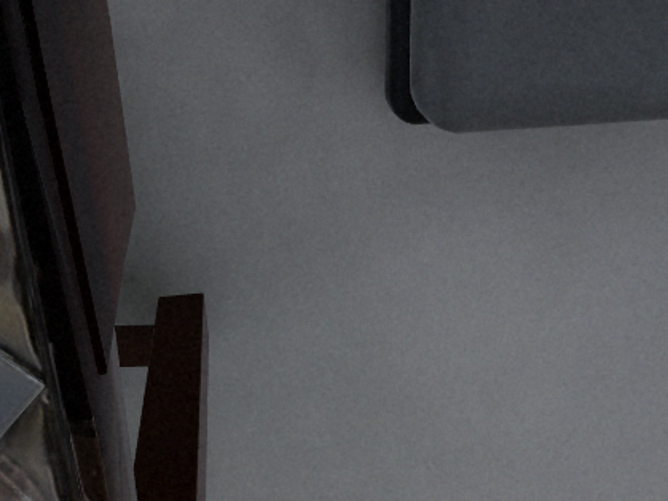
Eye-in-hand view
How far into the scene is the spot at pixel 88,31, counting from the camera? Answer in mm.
Roughly 289 mm.
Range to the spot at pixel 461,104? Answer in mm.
Maybe 748 mm.
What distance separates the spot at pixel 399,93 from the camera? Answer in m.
0.833 m.
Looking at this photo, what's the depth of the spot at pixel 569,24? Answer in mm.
That's 735 mm.
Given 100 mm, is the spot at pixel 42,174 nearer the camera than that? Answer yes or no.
No.
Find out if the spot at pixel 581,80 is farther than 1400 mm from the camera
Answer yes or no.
No.
